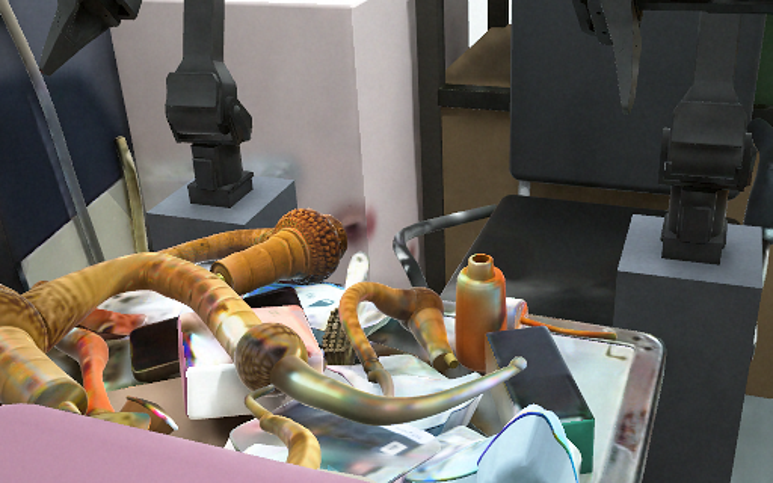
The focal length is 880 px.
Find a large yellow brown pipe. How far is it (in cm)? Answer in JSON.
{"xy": [49, 385], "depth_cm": 62.4}
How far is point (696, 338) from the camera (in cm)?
91.6
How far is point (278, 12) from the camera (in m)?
1.470
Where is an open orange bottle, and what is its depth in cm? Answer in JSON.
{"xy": [474, 281], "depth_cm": 73.5}
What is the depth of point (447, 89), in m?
1.687
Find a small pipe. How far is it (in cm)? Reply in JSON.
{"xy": [417, 301], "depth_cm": 80.2}
